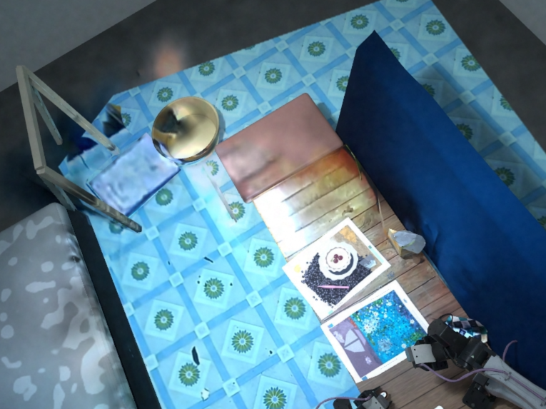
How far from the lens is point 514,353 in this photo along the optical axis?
1.57m

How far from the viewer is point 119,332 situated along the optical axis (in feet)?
6.88

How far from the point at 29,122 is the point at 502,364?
1755 mm

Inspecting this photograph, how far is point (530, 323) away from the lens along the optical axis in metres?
1.43

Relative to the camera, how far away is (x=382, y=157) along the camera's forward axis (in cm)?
182.8

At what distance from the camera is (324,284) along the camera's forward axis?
6.041 ft

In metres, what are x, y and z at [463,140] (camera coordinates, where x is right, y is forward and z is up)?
(0.580, 1.442, 0.195)

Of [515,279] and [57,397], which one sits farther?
[57,397]

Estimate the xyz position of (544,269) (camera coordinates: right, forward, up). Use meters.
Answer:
(0.745, 1.299, -0.178)

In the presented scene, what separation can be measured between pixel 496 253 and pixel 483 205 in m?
0.16

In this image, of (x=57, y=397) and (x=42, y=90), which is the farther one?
(x=42, y=90)

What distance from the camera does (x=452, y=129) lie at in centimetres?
146.5

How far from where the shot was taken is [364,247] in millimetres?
1859

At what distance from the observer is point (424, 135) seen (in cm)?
152.4

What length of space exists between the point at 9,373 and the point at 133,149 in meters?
1.22

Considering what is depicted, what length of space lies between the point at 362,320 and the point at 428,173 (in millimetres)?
593

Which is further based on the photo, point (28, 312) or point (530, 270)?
point (28, 312)
